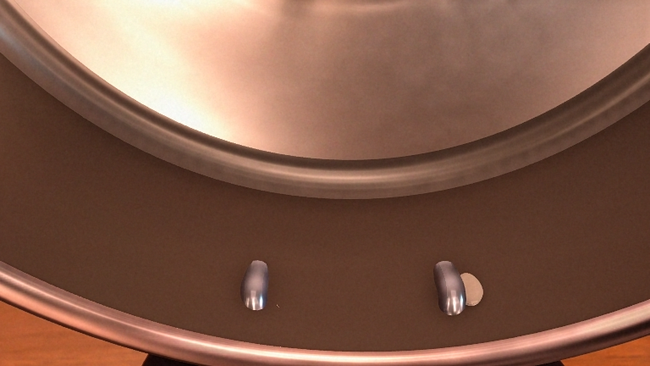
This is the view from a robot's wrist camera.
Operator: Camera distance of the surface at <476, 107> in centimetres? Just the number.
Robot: 7.4
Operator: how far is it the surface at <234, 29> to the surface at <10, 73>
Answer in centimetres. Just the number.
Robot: 2.4
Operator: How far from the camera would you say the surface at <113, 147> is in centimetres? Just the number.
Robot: 7.1
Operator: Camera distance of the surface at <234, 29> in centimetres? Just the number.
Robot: 6.8
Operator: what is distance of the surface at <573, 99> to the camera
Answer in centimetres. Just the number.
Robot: 7.3
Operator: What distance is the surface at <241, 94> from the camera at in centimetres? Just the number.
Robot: 7.3
